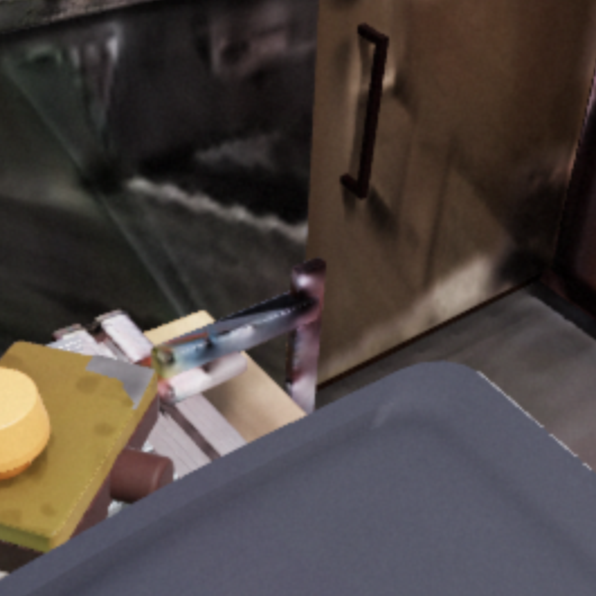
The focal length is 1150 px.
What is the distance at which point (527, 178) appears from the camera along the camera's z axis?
163.7 centimetres

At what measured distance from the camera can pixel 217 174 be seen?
123.0 cm

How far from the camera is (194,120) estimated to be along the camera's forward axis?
117.3cm

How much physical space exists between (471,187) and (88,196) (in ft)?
1.984

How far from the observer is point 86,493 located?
496 millimetres

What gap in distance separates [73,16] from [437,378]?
745mm

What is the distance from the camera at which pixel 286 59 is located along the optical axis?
1205 millimetres

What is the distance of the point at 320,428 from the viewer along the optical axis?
33.3 centimetres

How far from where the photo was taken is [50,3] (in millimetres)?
988

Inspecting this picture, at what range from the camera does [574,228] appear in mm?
1728

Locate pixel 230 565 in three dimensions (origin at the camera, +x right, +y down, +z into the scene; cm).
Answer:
(-1.7, 6.9, 29.9)

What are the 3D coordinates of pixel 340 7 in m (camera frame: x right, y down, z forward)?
(0.047, -0.306, 1.243)

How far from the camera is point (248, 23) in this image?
115.0cm

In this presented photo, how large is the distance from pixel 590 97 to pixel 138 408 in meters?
1.228

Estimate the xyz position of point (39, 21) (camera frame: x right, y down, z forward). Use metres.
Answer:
(-0.208, -0.225, 0.993)
